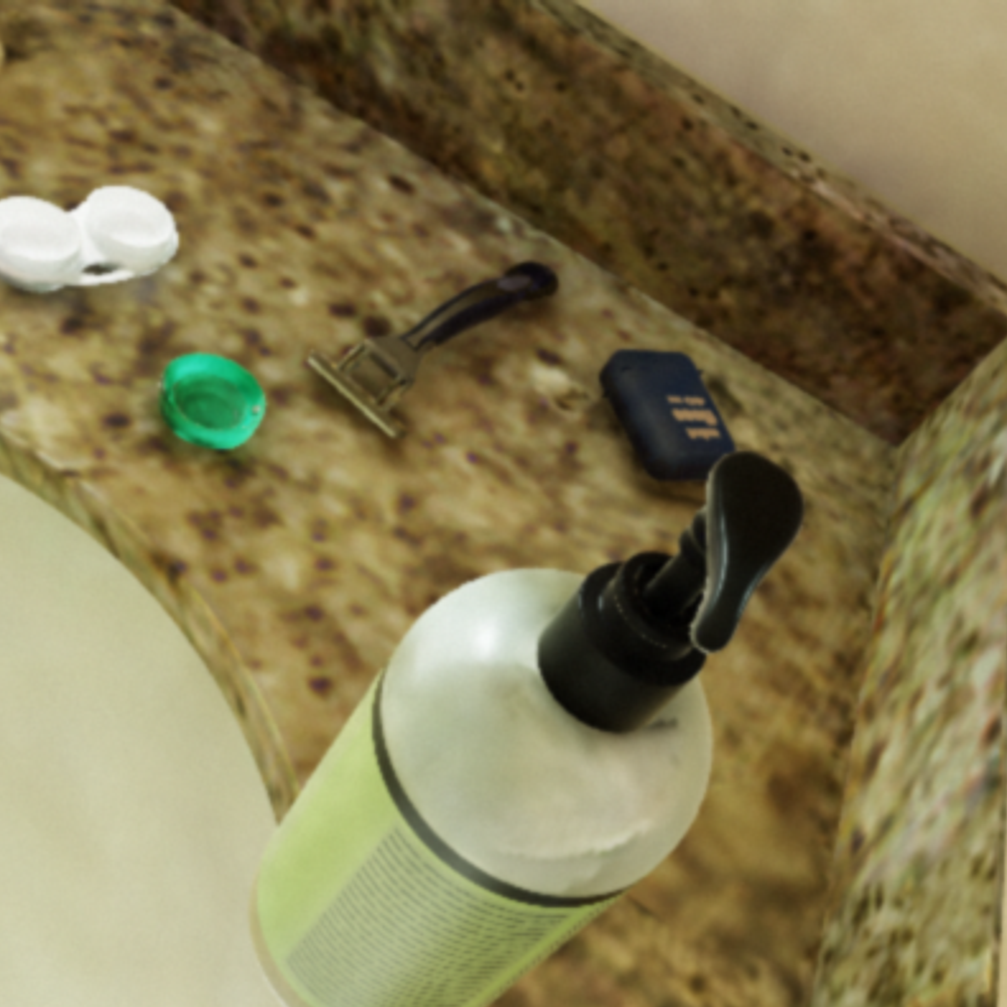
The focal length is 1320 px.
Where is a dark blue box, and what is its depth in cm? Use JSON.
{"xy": [676, 444], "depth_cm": 46.8}
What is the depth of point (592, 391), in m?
0.493
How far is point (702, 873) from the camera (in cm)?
39.1
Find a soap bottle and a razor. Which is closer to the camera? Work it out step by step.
Soap bottle: pixel (404, 911), depth: about 25.7 cm
Razor: pixel (406, 345), depth: about 43.4 cm
Depths: 25.7 < 43.4
Answer: soap bottle
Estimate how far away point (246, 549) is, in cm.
38.4
